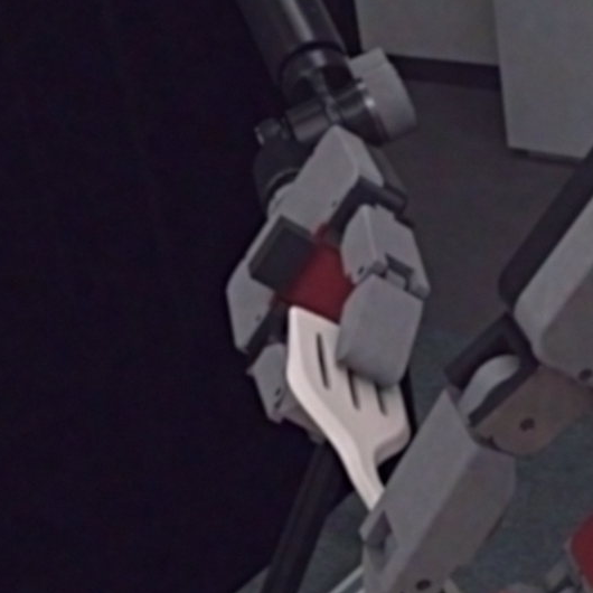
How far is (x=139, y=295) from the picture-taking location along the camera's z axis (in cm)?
186.9

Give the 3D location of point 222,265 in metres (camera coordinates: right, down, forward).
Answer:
(-0.111, -0.046, 1.995)

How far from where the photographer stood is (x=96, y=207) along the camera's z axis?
180.8 centimetres

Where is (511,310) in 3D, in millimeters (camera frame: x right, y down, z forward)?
(76, 5, 475)

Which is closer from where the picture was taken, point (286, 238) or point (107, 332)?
point (286, 238)

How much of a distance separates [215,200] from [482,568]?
0.709m

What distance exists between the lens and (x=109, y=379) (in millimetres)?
1893

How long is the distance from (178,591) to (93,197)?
638 millimetres

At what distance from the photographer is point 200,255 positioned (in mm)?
1976

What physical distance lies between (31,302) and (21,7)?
37.9 centimetres

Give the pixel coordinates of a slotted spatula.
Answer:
(366, 443)

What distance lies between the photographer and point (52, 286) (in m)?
1.750

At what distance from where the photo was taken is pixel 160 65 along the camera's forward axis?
185.2cm

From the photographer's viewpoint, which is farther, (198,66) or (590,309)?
(198,66)

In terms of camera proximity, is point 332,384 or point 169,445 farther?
point 169,445

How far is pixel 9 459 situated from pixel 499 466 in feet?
4.591

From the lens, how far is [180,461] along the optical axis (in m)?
1.991

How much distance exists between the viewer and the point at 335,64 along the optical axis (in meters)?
1.093
